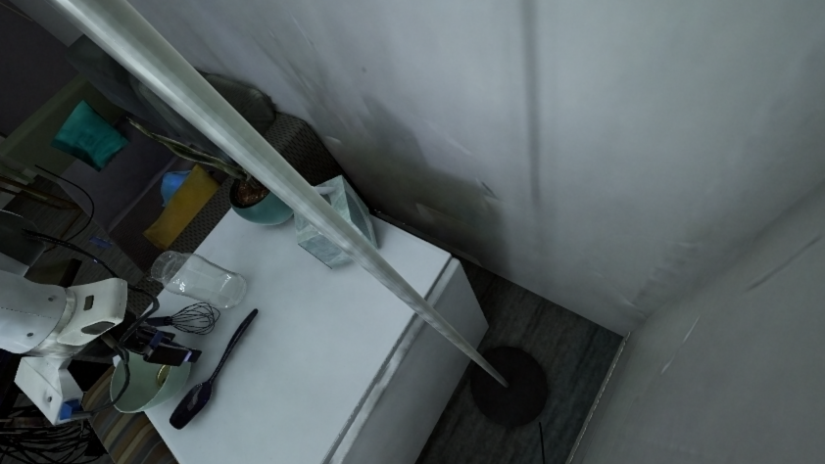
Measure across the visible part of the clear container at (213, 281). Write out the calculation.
Actual size ≈ 8.3 cm
Edge pixels: (192, 298), (205, 259)
Size in pixels = sqrt((205 - 192)^2 + (298 - 259)^2) = 41 px
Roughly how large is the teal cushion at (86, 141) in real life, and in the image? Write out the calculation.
Actual size ≈ 22.6 cm
Edge pixels: (73, 156), (106, 120)
Size in pixels = sqrt((106 - 73)^2 + (156 - 120)^2) = 49 px
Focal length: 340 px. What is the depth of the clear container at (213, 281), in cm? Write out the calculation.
Distance from the camera = focal length * actual size / size in pixels = 340 * 8.3 / 41 = 68.8 cm
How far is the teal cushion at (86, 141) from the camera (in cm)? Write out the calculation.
Distance from the camera = focal length * actual size / size in pixels = 340 * 22.6 / 49 = 156.8 cm
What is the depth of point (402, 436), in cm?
82.6
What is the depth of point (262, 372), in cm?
67.3
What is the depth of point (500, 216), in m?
0.873
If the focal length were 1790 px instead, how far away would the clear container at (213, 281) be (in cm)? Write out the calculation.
Distance from the camera = focal length * actual size / size in pixels = 1790 * 8.3 / 41 = 362.4 cm
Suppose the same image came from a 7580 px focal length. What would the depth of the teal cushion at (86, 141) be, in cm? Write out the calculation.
Distance from the camera = focal length * actual size / size in pixels = 7580 * 22.6 / 49 = 3496.1 cm
